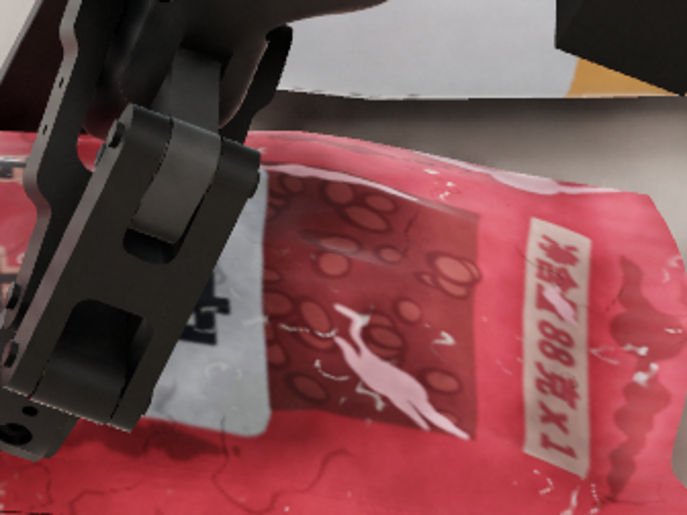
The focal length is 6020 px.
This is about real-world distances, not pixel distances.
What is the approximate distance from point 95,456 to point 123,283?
75mm

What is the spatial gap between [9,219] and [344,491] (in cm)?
8.5

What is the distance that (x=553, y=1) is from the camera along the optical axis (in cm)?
120.9

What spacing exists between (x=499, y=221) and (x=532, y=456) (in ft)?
0.213

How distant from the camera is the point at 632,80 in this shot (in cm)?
122.8

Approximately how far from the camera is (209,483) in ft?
3.659

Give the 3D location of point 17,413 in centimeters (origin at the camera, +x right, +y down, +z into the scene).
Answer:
(-5.9, 2.8, 109.3)

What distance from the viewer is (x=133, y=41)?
1062 millimetres

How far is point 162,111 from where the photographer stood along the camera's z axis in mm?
1051

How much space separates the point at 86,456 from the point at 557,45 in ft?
0.435

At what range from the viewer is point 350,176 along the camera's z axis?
1171mm

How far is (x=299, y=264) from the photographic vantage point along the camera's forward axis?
1.145 meters

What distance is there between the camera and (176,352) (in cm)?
112.4

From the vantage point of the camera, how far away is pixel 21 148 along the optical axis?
3.832 ft

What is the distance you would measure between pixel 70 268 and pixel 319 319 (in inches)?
3.95

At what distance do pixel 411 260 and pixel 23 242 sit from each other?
76 millimetres

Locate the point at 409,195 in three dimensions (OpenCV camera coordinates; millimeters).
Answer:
(13, -12, 1174)

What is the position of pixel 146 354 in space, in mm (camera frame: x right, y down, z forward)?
(-35, 17, 1055)
